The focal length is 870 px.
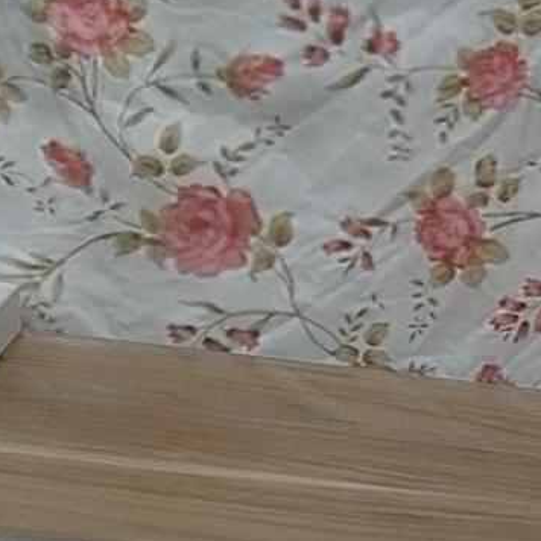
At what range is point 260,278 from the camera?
2.439ft

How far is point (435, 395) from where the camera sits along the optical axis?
731 mm

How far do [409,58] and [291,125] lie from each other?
4.15 inches

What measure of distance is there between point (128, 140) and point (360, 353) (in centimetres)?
26.6

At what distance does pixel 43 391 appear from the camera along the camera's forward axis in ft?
2.245

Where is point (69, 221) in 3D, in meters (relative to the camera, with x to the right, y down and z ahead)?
(-0.170, -0.041, 0.756)

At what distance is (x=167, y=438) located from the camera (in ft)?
2.101

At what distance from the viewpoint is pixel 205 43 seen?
26.76 inches

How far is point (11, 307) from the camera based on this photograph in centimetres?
73.3

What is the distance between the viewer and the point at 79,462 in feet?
1.985

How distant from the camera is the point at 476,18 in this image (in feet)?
2.187

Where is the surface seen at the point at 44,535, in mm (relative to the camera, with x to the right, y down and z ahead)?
(-138, 163, 535)

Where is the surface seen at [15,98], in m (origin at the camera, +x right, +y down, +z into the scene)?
(-0.202, -0.136, 0.722)

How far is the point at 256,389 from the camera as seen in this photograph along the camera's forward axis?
0.714 m

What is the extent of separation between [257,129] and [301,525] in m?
0.314
